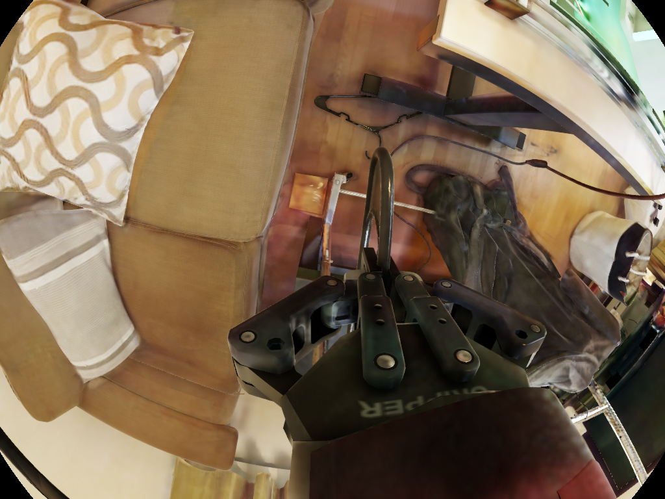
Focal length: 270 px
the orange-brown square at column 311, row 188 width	12.2 centimeters
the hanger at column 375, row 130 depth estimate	87.7 centimeters
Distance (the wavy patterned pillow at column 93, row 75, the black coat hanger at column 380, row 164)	50.5 centimeters
